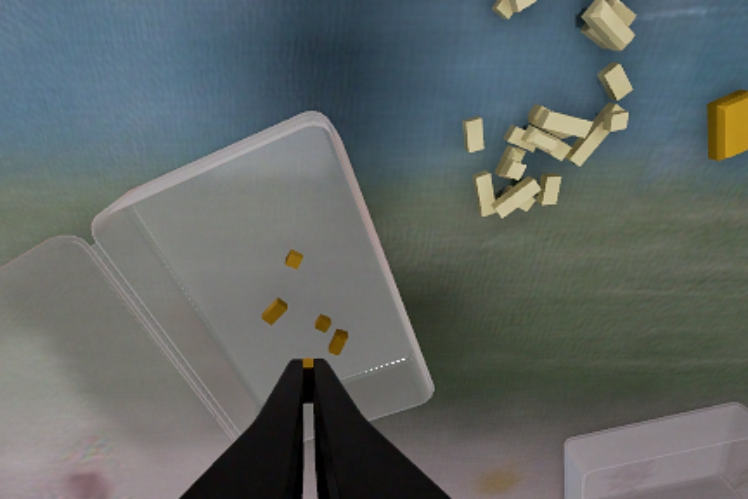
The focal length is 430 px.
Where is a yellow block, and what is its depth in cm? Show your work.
Pixel: (735, 141)
Edges: (729, 93), (729, 157)
Size in the image = 157 − 93 = 64 px
Real size ≈ 1.7 cm
Distance = focal length × real size ÷ size in the image = 430 × 1.7 ÷ 64 = 11.4 cm
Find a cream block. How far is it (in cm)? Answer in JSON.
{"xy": [532, 186], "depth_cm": 11.7}
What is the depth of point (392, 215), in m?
0.129
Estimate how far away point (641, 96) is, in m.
0.114
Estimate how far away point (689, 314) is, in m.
0.151
